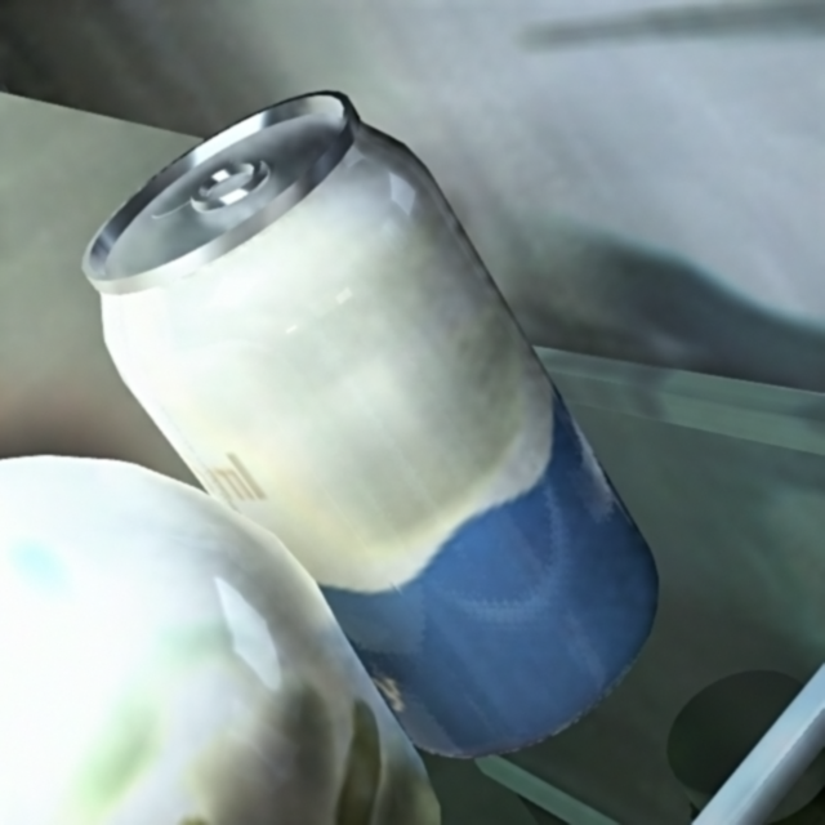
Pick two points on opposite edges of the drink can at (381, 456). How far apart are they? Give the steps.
Actual size ~ 12.8 cm
Edge pixels: (199, 144), (546, 738)
Apparent size = sqrt((546 - 199)**2 + (738 - 144)**2) = 688 px
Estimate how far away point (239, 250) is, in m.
0.23
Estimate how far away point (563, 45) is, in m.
0.32
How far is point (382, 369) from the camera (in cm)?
24.0
